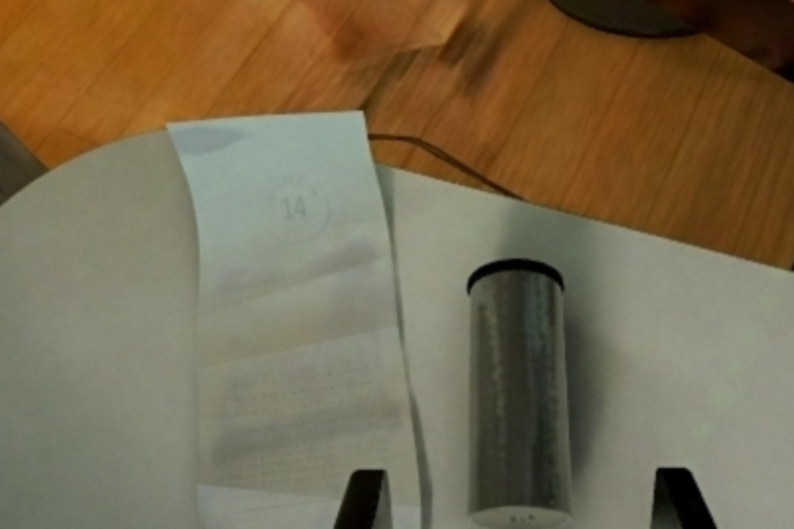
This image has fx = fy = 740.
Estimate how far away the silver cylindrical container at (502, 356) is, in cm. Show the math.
Physical size ~ 3.1 cm
Edges: (468, 394), (566, 394)
Apparent size = 566 - 468 = 98 px
Distance from the camera = focal length * physical size / apparent size = 740 * 3.1 / 98 = 23.4 cm
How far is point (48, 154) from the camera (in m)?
1.319
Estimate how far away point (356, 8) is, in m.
1.403
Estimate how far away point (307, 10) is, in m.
1.416
